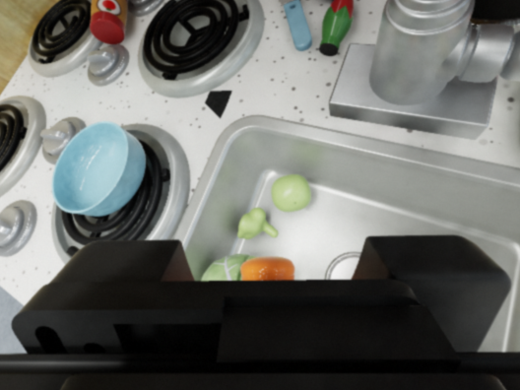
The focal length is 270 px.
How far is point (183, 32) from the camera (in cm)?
28.1
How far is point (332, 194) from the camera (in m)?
0.247
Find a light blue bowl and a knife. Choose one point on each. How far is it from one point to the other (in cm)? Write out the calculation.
Light blue bowl: at (103, 153), depth: about 23.0 cm
Knife: at (300, 37), depth: about 22.6 cm
Difference across the image: about 19.3 cm
Depth difference = 23.0 - 22.6 = 0.4 cm
Straight-line distance = sqrt(difference across the image^2 + depth difference^2) = sqrt(19.3^2 + 0.4^2) = 19.3 cm
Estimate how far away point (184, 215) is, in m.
0.206
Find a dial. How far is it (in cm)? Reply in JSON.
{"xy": [3, 230], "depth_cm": 24.5}
